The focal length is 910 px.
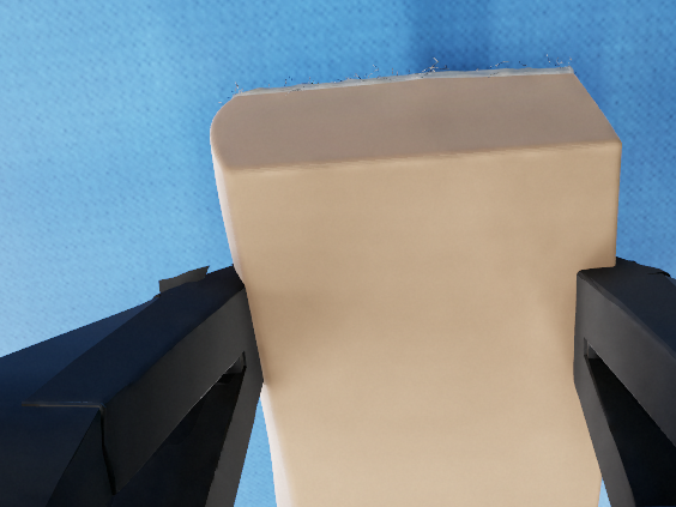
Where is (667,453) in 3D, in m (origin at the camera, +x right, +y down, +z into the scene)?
(0.046, 0.028, 0.124)

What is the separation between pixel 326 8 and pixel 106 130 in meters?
0.057

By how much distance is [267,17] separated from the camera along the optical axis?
18.9 cm

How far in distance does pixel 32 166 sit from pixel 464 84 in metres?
0.109

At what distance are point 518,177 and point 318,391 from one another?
0.050m

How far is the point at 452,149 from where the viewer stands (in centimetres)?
12.8

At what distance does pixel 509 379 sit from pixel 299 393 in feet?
0.114

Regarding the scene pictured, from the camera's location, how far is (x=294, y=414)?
0.507 feet

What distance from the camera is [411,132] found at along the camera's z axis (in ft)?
0.443

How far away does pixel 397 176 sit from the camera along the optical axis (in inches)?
5.09

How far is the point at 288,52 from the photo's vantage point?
0.193 meters

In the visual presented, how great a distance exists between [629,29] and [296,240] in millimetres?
93

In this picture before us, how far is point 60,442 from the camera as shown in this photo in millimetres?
89

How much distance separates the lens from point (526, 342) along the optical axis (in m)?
0.143

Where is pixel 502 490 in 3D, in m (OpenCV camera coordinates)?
(0.030, 0.042, 0.162)

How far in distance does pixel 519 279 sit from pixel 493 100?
0.096 feet

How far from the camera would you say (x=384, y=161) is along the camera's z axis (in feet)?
0.421

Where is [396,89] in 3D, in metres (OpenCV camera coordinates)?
(0.010, -0.027, 0.151)
